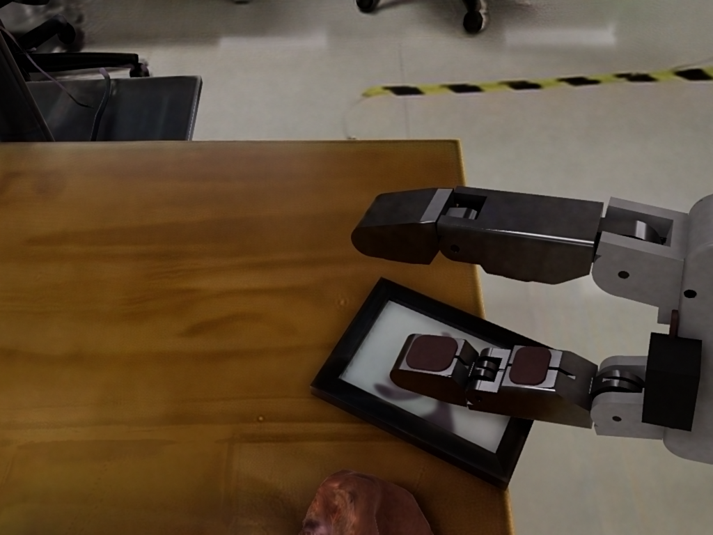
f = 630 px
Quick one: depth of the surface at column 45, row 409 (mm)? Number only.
481
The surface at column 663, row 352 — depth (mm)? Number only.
297
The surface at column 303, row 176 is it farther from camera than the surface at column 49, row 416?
yes
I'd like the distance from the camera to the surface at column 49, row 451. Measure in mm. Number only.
460
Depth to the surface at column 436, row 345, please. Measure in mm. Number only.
418
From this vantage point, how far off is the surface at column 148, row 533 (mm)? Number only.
424
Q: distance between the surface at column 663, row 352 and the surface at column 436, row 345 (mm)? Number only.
152
